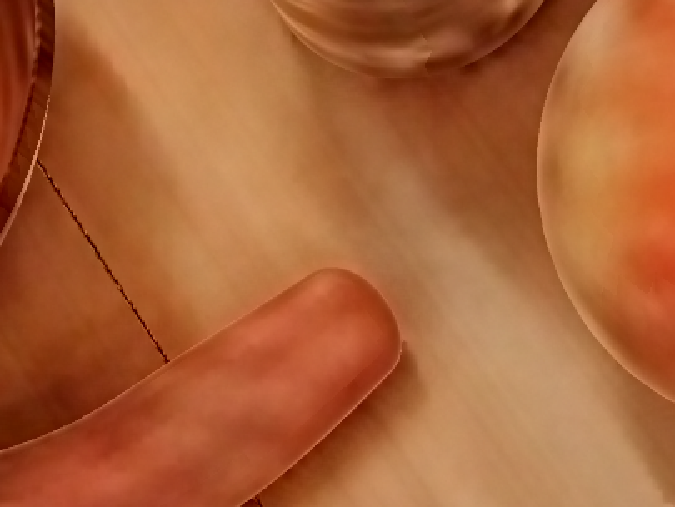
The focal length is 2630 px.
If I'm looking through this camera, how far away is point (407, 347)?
The z-distance from the camera to point (407, 347) is 49.0 cm.
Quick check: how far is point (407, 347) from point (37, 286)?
Measured point to point, point (407, 347) and point (37, 286) are 7.5 cm apart.
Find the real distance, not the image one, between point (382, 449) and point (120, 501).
A straight line from point (382, 449) to point (120, 501) would be 5.1 cm long.
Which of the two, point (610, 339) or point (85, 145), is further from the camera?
Of point (610, 339) and point (85, 145), the camera is farther from point (85, 145).
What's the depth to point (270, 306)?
Relative to the camera, point (270, 306) sits at a depth of 47.4 cm.
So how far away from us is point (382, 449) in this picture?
Along the camera's viewing axis, point (382, 449) is 48.5 cm out.
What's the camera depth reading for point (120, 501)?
From where the picture was taken, point (120, 501) is about 46.6 cm away.
